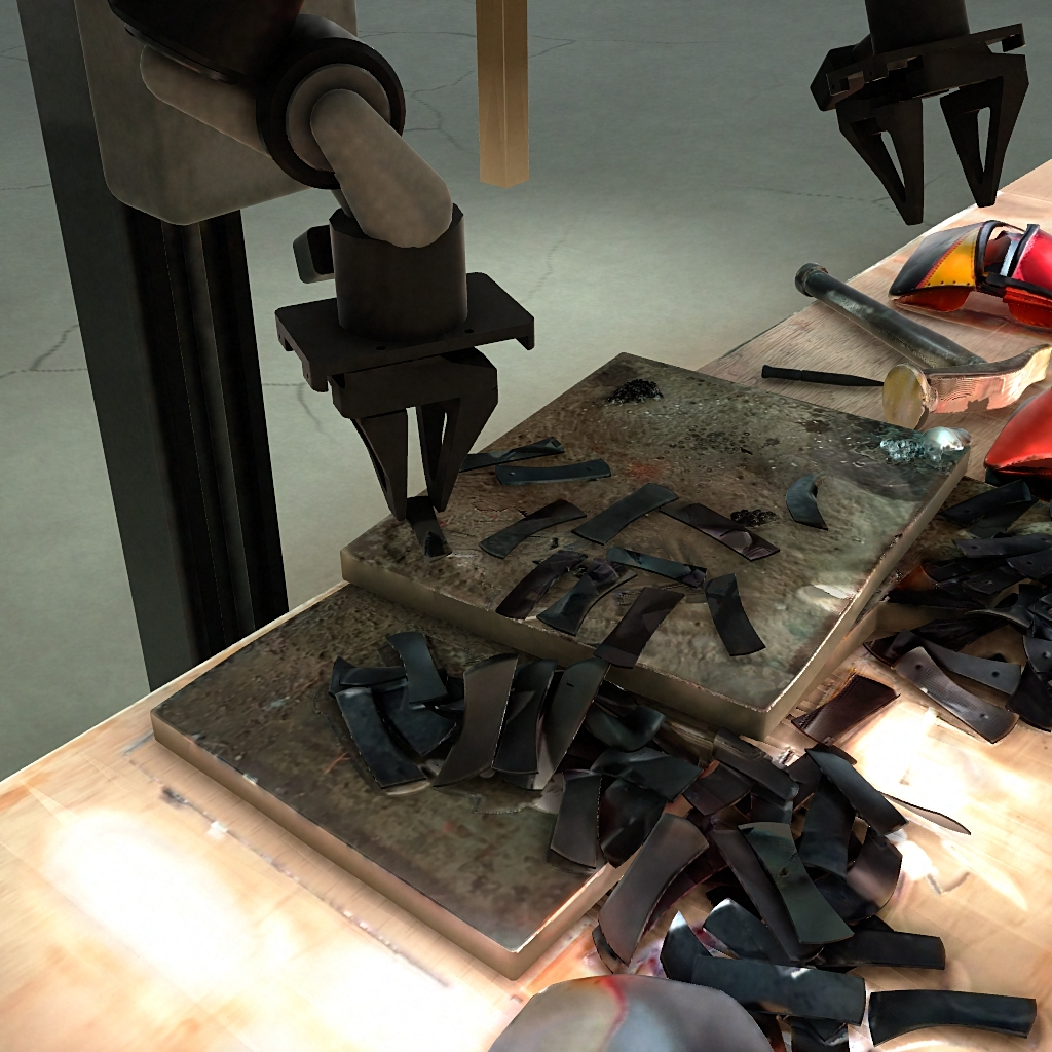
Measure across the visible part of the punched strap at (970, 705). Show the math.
Physical size ≈ 6.0 cm
Endpoints: (902, 656), (1009, 732)
Size in the image = √((1009 - 902)² + (732 - 656)²) = 131 px
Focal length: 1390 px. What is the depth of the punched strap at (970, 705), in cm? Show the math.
Depth = focal length · physical size / size in the image = 1390 · 6.0 / 131 = 63.7 cm
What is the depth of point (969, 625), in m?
0.660
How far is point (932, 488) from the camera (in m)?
0.725
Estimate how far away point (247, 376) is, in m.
1.107
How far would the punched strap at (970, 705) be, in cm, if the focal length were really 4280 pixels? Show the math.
Depth = focal length · physical size / size in the image = 4280 · 6.0 / 131 = 196.0 cm
